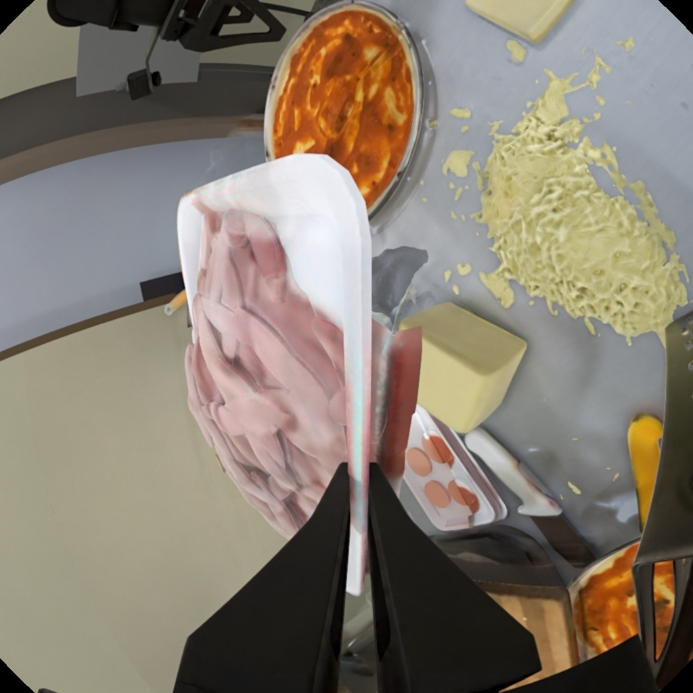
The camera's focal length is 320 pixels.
I want the one farther from the camera, the white handled knife at (517, 471) or the pale yellow cheese block at (471, 349). Answer in a sentence. Answer: The white handled knife lies farther out.
Depth of the surface at (536, 543) from the viewer? Answer in a sentence. Answer: That's 28.8 cm.
In this photo, does the surface at (371, 40) lie less than 50 cm from the point the shot was taken from? Yes or no? Answer: yes
